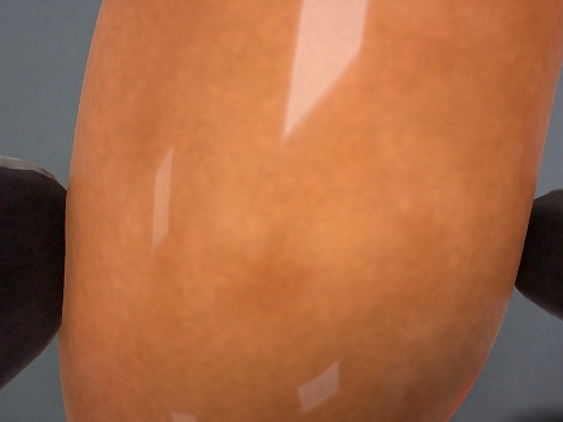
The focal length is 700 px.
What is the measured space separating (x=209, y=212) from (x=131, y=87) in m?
0.02

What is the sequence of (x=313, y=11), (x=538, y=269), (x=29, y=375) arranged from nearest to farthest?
(x=313, y=11) → (x=538, y=269) → (x=29, y=375)

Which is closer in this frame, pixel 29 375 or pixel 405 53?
pixel 405 53

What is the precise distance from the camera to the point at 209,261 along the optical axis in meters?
0.08

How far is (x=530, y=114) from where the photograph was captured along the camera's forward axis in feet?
0.27

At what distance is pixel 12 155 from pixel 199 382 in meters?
0.21

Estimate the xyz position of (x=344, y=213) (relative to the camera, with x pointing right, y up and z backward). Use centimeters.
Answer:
(0.7, 0.0, -7.5)

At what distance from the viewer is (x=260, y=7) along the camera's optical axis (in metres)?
0.07

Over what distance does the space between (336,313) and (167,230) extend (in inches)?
0.81

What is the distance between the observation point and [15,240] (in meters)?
0.08

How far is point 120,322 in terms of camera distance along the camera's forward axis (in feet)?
0.27

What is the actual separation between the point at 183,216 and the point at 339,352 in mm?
23

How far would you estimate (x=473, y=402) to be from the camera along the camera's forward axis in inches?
10.95

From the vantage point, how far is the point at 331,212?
0.245 ft

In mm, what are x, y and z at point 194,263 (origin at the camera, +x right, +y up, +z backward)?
(-10, -6, -76)

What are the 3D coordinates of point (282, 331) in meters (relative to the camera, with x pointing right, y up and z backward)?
(0.000, -0.013, -0.077)

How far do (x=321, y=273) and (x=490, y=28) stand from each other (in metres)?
0.03

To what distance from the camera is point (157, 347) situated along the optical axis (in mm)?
80

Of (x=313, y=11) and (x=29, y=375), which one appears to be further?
(x=29, y=375)

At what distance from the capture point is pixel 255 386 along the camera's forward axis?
79 millimetres

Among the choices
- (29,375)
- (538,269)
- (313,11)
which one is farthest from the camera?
(29,375)

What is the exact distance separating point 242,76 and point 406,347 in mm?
36

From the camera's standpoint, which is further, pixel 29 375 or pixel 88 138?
pixel 29 375
